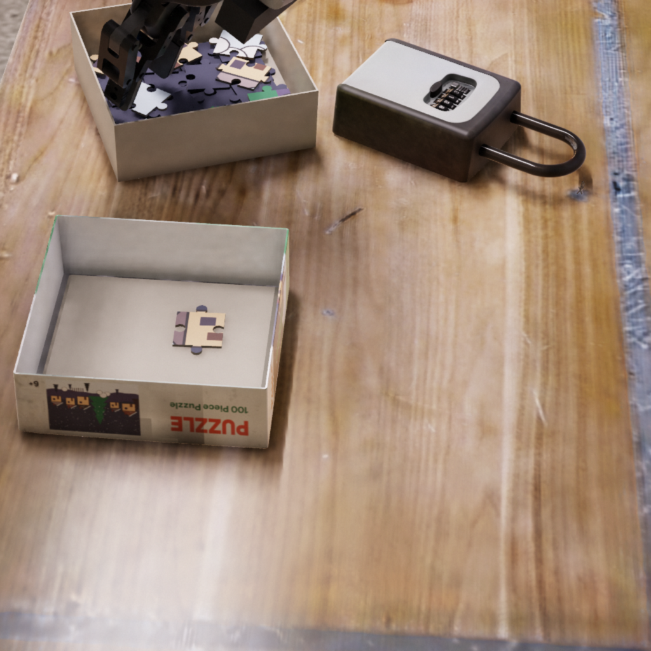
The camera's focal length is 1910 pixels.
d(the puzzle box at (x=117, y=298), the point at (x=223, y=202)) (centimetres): 13
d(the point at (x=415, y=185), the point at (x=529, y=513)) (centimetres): 32
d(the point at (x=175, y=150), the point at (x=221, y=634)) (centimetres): 43
